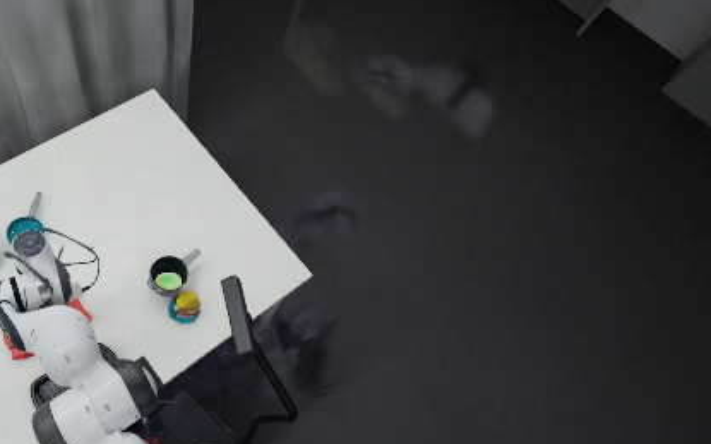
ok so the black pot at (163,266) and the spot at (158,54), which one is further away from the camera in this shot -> the spot at (158,54)
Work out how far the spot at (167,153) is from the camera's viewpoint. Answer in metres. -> 1.81 metres
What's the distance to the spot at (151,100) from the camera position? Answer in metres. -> 1.90 metres
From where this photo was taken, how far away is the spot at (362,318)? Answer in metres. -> 2.65 metres
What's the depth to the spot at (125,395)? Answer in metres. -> 0.81 metres
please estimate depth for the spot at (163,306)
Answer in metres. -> 1.55 metres
